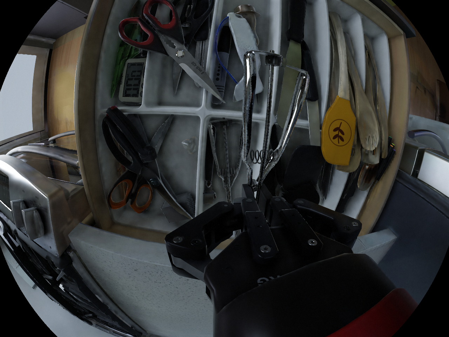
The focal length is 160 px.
vertical aim offset for the wooden utensil at (365, 117), gripper frame: 10 centimeters up
the open drawer at (88, 116) left-right offset from the jaws: 25 centimeters to the left
closer to TCP (the yellow spatula at (335, 148)/the black handled scissors at (196, 22)): the yellow spatula
the open drawer at (88, 116) ahead of fingertips along the approach axis: 6 centimeters
Wrist-cam up/down from the tool axis toward the open drawer at (88, 116): up
the wooden utensil at (365, 117) axial distance ahead of gripper: 6 centimeters
TCP lateral offset to the wooden utensil at (365, 117): 22 centimeters to the right
